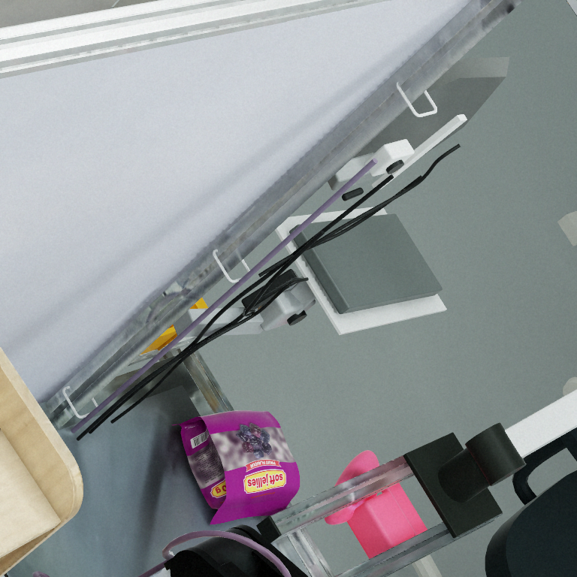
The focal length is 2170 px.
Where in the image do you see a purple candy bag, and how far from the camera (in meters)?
(249, 452), 2.888 meters

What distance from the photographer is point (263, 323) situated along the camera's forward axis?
2.73 meters

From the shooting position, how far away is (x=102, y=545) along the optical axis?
9.032 feet

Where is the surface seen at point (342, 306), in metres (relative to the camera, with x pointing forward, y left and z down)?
(2.686, -0.067, 0.022)

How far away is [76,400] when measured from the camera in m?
2.78

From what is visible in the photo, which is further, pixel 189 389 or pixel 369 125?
pixel 189 389

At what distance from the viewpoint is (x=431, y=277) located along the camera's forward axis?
2.93 meters

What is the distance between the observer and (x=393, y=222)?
293.4 cm

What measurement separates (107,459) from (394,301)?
0.43 metres

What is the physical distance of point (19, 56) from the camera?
5.583 feet

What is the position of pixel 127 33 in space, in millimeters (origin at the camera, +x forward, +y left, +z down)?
(1796, 133, -211)

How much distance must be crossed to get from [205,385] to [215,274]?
0.47m

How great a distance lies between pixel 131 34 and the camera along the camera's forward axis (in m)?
1.80

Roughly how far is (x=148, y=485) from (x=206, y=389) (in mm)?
213

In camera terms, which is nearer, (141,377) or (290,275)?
(290,275)

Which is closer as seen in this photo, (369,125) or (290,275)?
(369,125)

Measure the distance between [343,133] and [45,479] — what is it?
1.735ft

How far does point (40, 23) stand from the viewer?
5.698 feet
